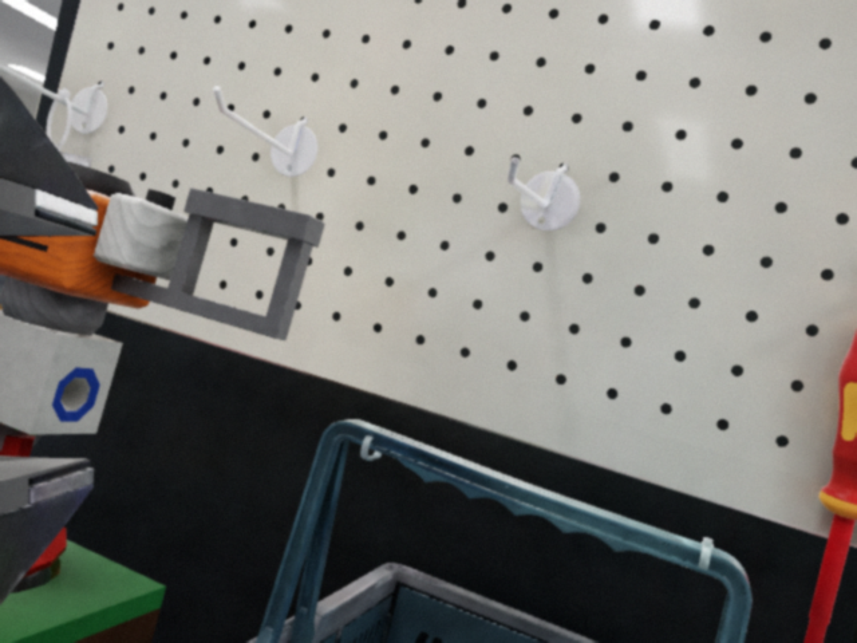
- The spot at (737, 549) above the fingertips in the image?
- no
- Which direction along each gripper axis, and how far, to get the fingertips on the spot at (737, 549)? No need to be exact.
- 24 cm right, 12 cm down, 34 cm forward
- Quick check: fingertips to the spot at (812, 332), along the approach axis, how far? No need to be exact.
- ~33 cm
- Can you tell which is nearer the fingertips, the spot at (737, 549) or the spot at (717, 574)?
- the spot at (717, 574)
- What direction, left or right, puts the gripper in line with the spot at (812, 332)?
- right
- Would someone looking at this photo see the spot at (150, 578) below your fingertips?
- yes
